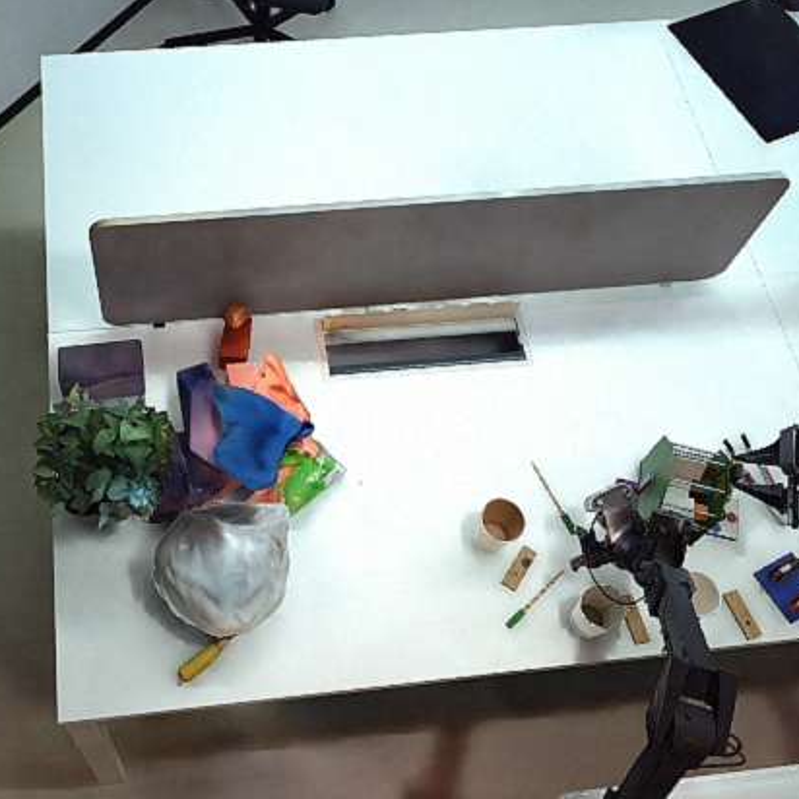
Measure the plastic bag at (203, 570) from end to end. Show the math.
Actual span ≈ 21.5 cm
Opposite edges: (153, 572), (290, 567)
Apparent span = sqrt((290 - 153)^2 + (572 - 567)^2) = 137 px
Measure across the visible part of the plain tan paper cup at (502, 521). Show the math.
Actual span ≈ 9.7 cm
Opposite edges: (493, 554), (509, 500)
Apparent span = sqrt((509 - 493)^2 + (554 - 500)^2) = 56 px
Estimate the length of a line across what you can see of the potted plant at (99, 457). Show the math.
Actual span ≈ 21.2 cm
Opposite edges: (34, 447), (170, 470)
Apparent span = sqrt((170 - 34)^2 + (470 - 447)^2) = 138 px
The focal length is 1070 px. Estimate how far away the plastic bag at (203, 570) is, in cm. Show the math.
Distance = focal length * actual span / apparent span = 1070 * 21.5 / 137 = 167.9 cm
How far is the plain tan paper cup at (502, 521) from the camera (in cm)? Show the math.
Distance = focal length * actual span / apparent span = 1070 * 9.7 / 56 = 185.3 cm
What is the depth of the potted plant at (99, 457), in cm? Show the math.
Distance = focal length * actual span / apparent span = 1070 * 21.2 / 138 = 164.4 cm
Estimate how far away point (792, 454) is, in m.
1.60
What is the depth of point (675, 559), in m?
1.57
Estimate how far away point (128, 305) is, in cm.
193.2
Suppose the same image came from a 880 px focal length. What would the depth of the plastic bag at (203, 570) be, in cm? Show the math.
Distance = focal length * actual span / apparent span = 880 * 21.5 / 137 = 138.1 cm
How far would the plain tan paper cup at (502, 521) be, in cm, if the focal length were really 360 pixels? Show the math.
Distance = focal length * actual span / apparent span = 360 * 9.7 / 56 = 62.4 cm
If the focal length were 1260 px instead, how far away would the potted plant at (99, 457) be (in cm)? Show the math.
Distance = focal length * actual span / apparent span = 1260 * 21.2 / 138 = 193.6 cm
